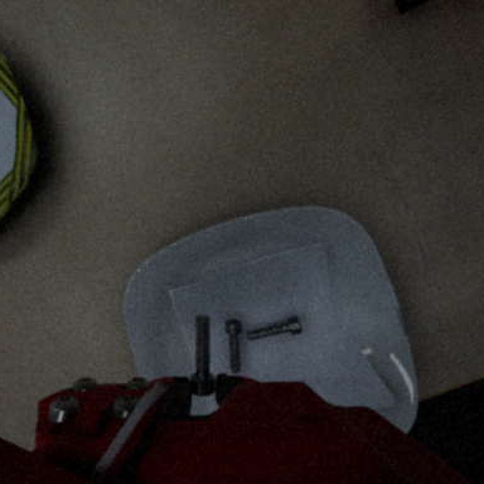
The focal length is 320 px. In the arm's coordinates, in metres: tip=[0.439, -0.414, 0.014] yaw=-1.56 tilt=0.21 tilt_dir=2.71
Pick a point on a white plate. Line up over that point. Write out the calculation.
White plate: pixel (368, 277)
Spot straight below the gripper: (192, 334)
Offset right in the image ≈ 0.096 m
Offset up in the image ≈ 0.038 m
Image right, in the arm's axes = (cos(yaw), sin(yaw)) = (cos(-1.56), sin(-1.56)) = (0.011, -1.000)
Image up, in the arm's axes = (-sin(yaw), cos(yaw)) = (1.000, 0.011)
Move = offset right × image right + offset up × image up = 0.096 × (0.011, -1.000) + 0.038 × (1.000, 0.011) = (0.039, -0.096) m
Goal = tip + move = (0.439, -0.414) + (0.039, -0.096) = (0.478, -0.510) m
Distance to move = √(0.039² + (-0.096)²) = 0.104 m
Lined up before moving (within 0.02 m)? 0.104 ≥ 0.02, so no
